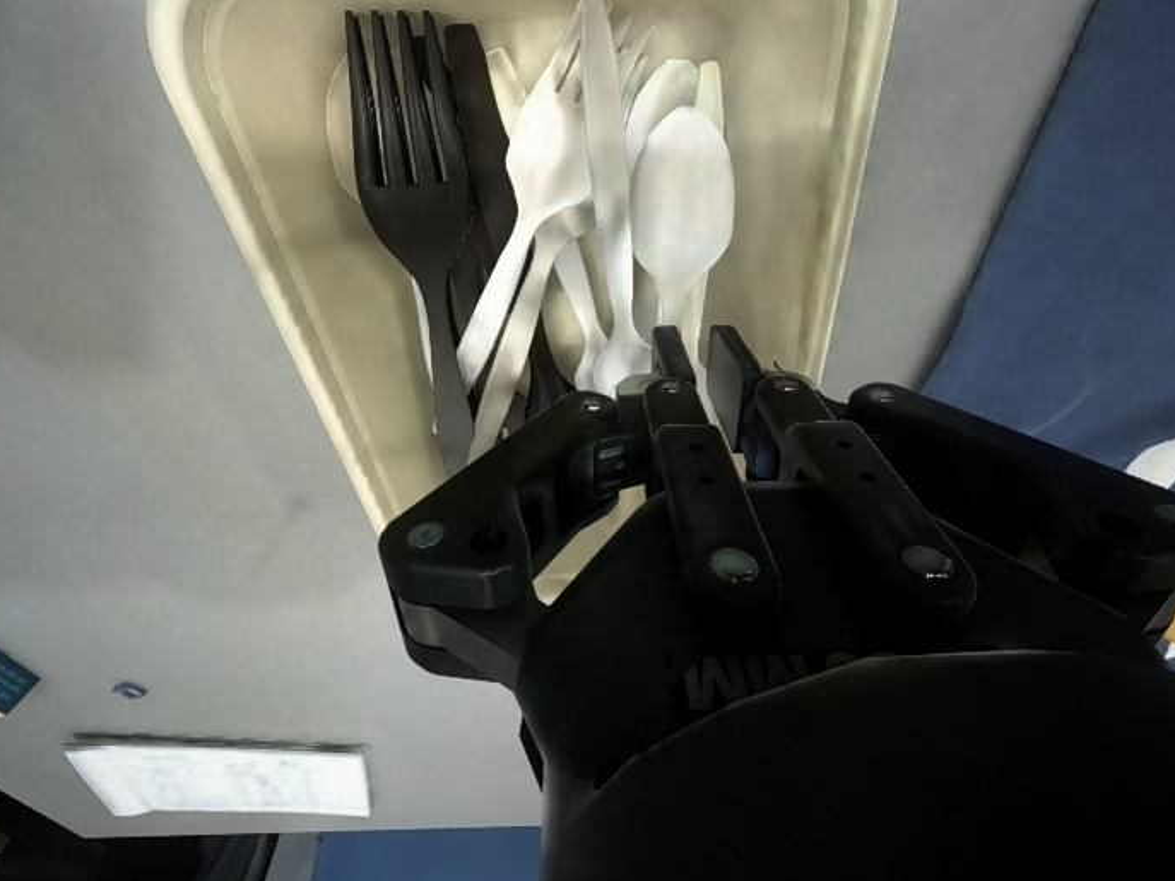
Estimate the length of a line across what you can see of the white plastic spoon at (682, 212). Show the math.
Actual size ~ 5.9 cm
Opposite edges: (682, 106), (682, 305)
Apparent size = 305 - 106 = 199 px
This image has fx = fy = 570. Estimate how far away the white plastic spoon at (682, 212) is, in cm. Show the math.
Distance = focal length * actual size / apparent size = 570 * 5.9 / 199 = 16.9 cm
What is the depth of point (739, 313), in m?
0.190
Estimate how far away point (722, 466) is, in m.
0.093
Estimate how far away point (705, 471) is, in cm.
9.2
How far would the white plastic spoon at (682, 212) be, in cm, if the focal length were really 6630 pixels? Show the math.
Distance = focal length * actual size / apparent size = 6630 * 5.9 / 199 = 196.6 cm
